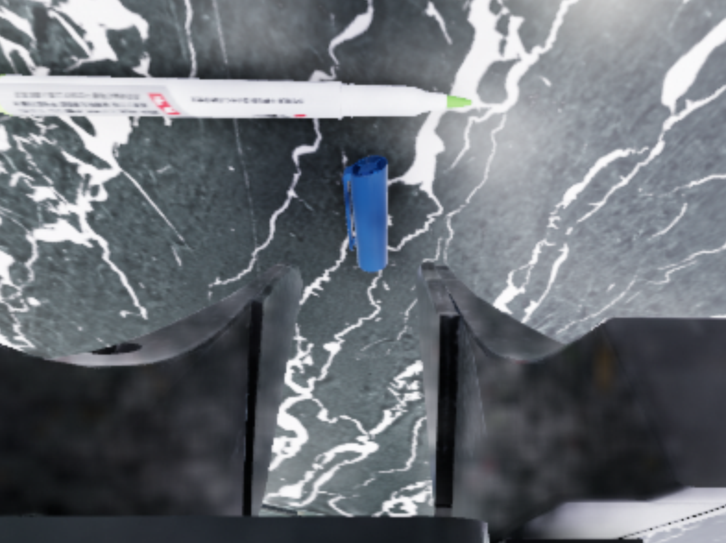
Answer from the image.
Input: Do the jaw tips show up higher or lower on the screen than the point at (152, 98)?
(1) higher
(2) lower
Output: (2) lower
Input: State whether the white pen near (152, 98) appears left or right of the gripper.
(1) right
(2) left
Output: (2) left
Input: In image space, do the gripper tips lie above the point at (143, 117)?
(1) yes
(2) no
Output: (2) no
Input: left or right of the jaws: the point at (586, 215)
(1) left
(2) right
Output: (2) right
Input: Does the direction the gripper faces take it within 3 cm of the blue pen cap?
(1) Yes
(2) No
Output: (1) Yes
